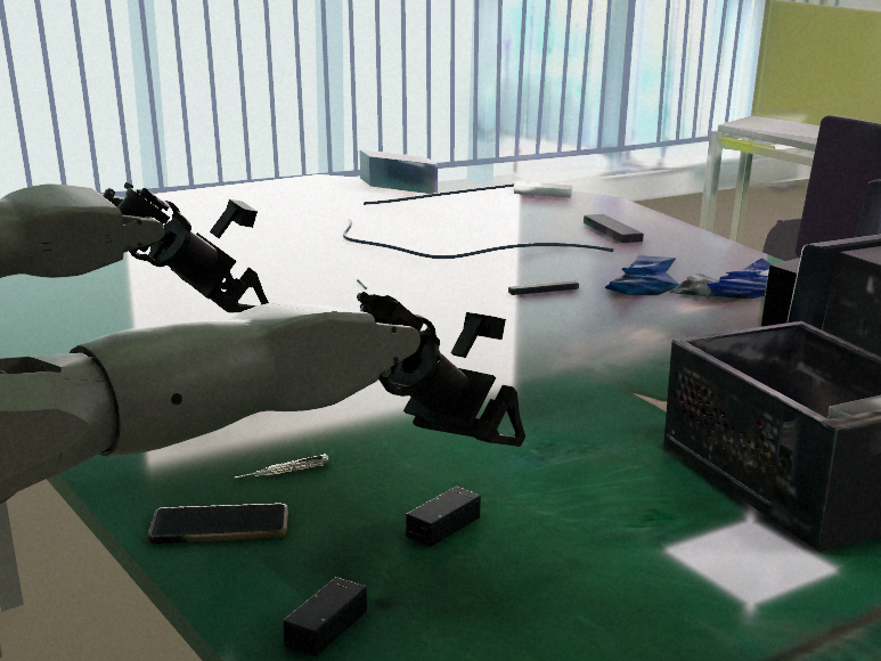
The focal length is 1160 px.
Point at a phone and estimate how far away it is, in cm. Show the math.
Position in the image: (180, 524)
Edges: (150, 526), (286, 520)
Size in pixels = sqrt((286 - 150)^2 + (526 - 520)^2) = 136 px
True size ≈ 16.9 cm
Depth = focal length * true size / size in pixels = 1160 * 16.9 / 136 = 144.1 cm
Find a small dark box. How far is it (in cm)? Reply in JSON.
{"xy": [320, 638], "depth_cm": 124.0}
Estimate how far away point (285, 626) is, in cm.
124.3
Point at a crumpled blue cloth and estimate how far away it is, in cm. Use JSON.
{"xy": [658, 279], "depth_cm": 249.4}
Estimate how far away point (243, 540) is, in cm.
145.9
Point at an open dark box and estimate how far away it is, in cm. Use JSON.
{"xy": [839, 474], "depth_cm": 144.7}
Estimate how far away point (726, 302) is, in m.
2.432
